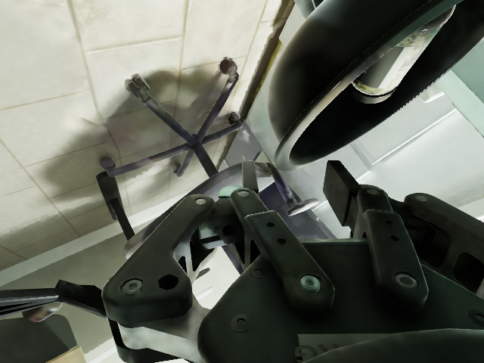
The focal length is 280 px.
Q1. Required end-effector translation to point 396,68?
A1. Right: 7.9 cm, up: 5.6 cm and forward: 5.3 cm.

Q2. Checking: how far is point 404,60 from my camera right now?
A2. 18.7 cm.

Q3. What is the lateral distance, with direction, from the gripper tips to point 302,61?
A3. Right: 0.5 cm.

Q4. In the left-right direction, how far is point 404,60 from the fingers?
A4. Right: 7.9 cm.

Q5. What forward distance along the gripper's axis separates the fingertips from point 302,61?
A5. 1.4 cm.

